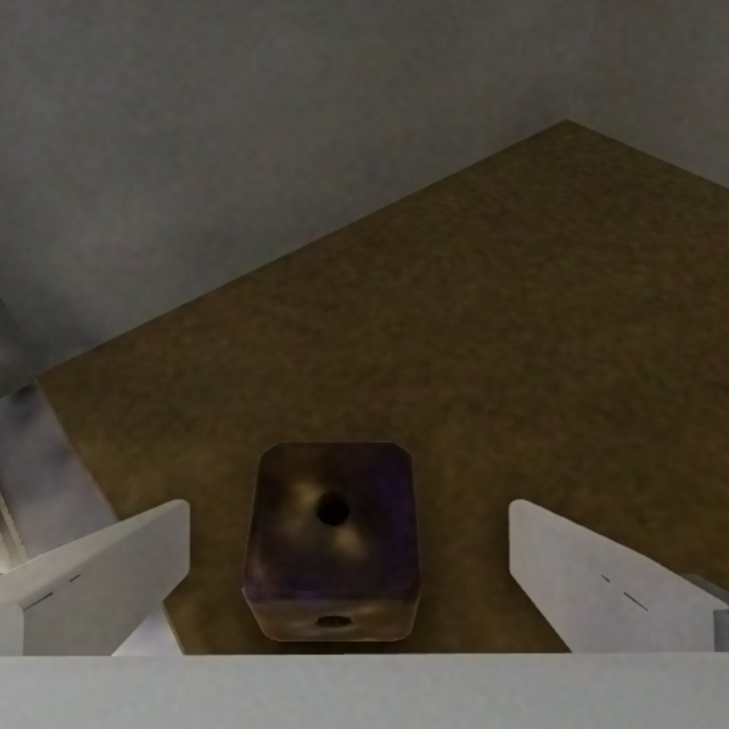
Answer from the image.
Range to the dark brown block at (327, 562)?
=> ~11.0 centimeters.
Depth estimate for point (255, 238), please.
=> ~21.9 centimeters.
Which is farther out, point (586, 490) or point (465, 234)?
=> Point (465, 234).
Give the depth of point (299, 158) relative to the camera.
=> ~21.0 centimeters.
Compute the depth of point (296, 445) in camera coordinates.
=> ~12.8 centimeters.
